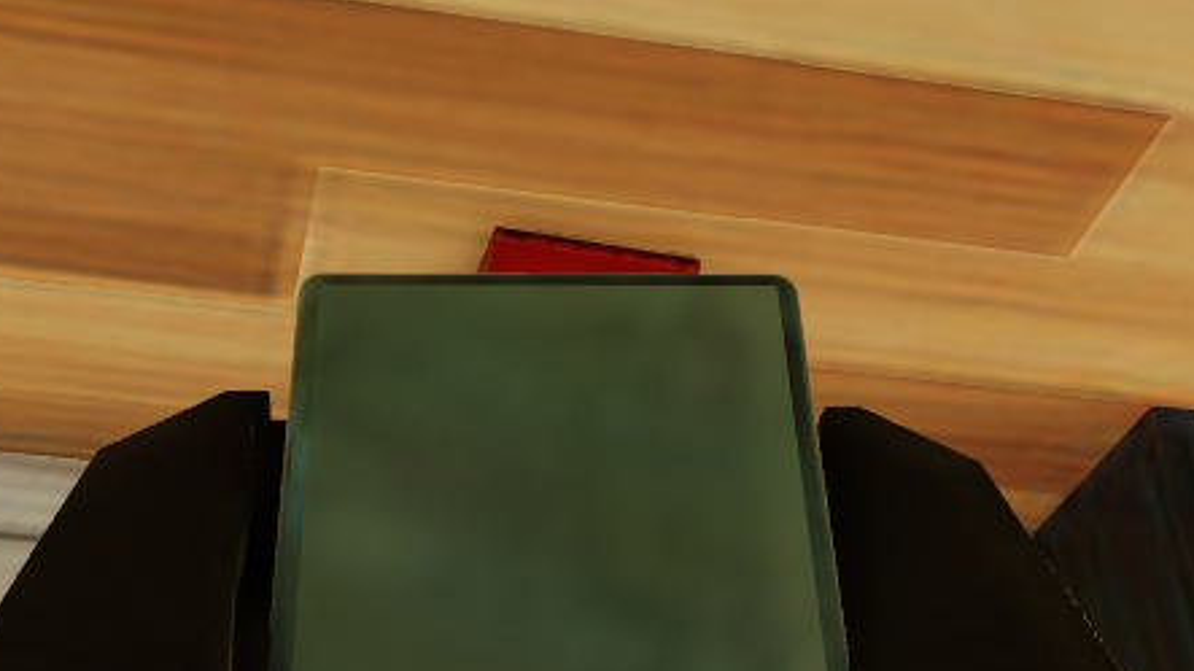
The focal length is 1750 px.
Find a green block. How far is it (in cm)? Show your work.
Location: (626, 499)
Opposite edges: (272, 599), (840, 604)
Span in the image = √((840 - 272)² + (604 - 599)²) = 568 px
Physical span ≈ 2.9 cm
Distance from the camera = focal length · physical span / span in the image = 1750 · 2.9 / 568 = 8.9 cm
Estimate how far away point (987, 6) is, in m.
0.204
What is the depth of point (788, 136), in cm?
22.1
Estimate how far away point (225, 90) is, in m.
0.214
